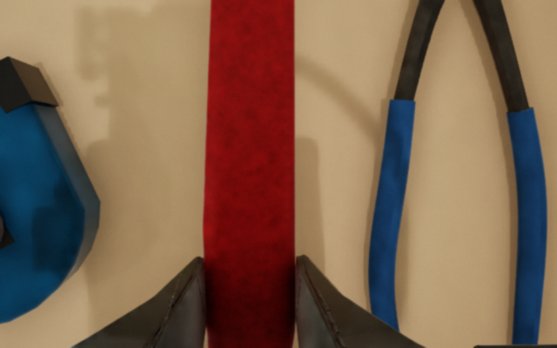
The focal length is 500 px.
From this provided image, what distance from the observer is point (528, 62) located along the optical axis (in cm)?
18.2

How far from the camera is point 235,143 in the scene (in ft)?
0.428

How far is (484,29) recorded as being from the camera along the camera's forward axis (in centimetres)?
17.0

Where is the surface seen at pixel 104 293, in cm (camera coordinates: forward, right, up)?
(17.0, -5.9, -4.1)

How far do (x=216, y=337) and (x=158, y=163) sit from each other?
0.205 feet

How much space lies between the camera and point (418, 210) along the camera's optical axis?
181 mm

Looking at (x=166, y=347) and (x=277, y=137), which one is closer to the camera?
(x=166, y=347)

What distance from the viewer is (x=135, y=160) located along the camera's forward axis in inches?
6.62

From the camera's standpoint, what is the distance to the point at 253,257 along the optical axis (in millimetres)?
135

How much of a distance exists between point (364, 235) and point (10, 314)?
114mm

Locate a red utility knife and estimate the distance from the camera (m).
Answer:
(238, 90), 0.129 m

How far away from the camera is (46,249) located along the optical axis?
0.139 metres

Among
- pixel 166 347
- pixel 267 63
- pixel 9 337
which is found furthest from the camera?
pixel 9 337

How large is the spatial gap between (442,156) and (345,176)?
0.037 meters

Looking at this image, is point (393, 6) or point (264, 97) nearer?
point (264, 97)

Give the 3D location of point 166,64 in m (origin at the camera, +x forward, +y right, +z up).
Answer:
(0.167, -0.037, 0.036)

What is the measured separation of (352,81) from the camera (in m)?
0.175

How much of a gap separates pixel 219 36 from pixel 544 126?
0.128 m
